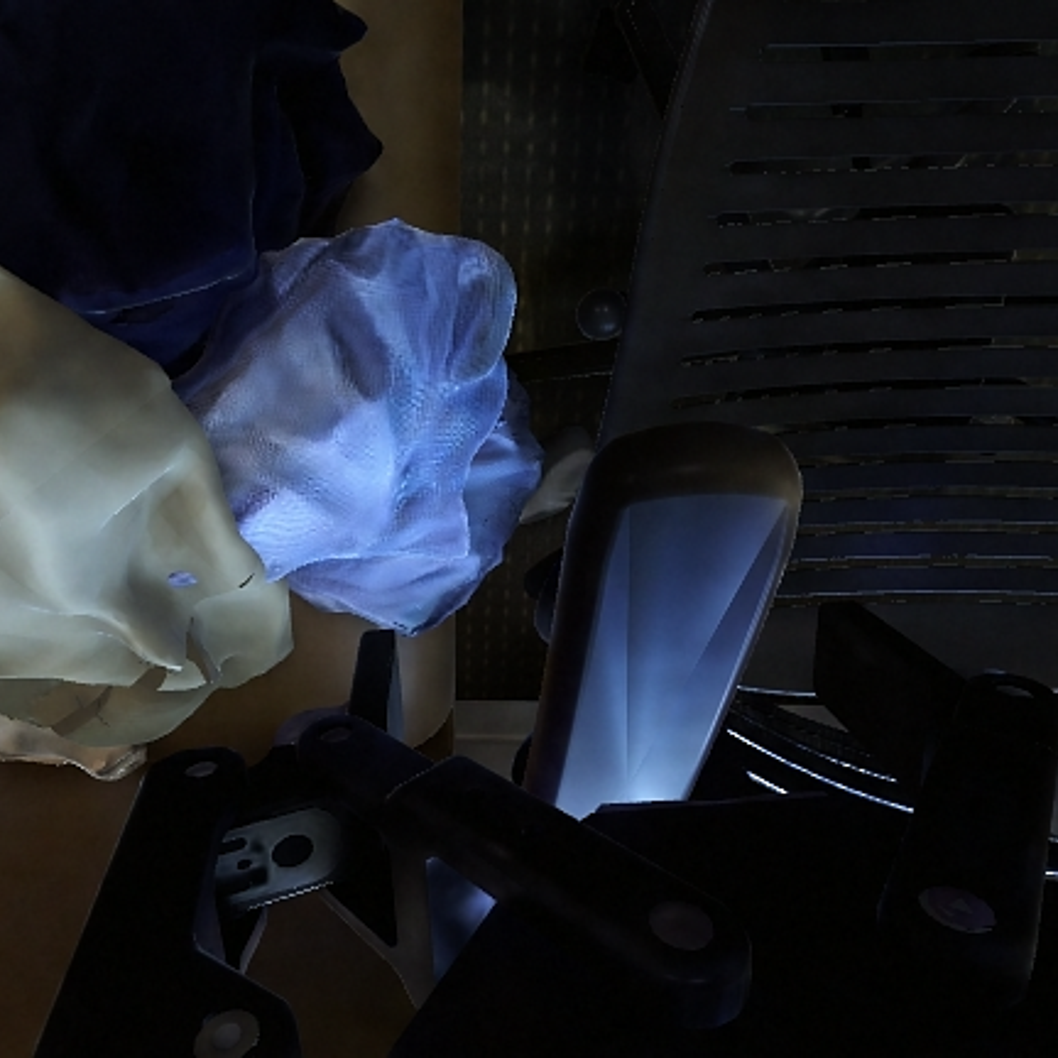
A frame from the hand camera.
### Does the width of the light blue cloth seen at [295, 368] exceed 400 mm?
no

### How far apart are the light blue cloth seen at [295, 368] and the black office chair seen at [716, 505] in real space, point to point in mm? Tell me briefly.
Around 281 mm, point to point.

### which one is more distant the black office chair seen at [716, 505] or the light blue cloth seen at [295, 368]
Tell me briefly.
The light blue cloth is deeper.

